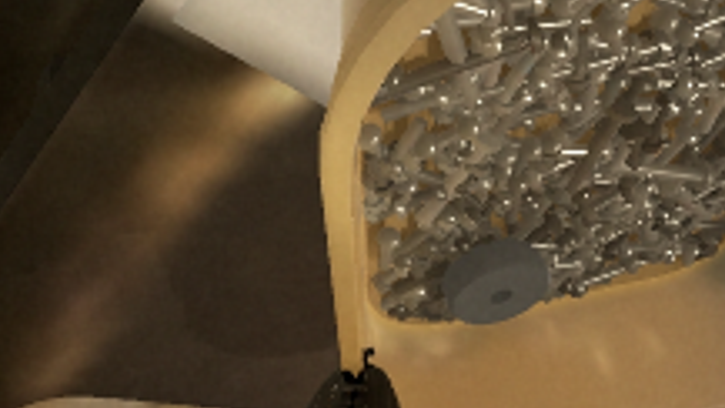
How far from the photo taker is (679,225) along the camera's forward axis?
0.205m

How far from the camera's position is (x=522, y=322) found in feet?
0.745

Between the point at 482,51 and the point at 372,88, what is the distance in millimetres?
76

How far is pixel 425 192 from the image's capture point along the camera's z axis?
0.571 feet

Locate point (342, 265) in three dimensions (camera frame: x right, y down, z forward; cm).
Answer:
(-0.2, 0.8, 9.5)

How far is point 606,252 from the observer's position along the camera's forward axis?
0.701 ft

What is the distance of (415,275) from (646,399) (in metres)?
0.083

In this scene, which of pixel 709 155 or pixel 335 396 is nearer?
pixel 335 396

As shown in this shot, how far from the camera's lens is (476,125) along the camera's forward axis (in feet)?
0.510

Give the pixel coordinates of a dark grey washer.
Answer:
(509,275)

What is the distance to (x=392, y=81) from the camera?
5.61 inches

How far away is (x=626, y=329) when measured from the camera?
0.740ft

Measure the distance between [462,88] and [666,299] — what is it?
0.128 metres

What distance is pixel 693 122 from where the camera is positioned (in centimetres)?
17.7

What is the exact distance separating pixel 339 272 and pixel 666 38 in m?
0.099

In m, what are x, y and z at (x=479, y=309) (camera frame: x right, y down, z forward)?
(0.035, 0.029, 0.201)
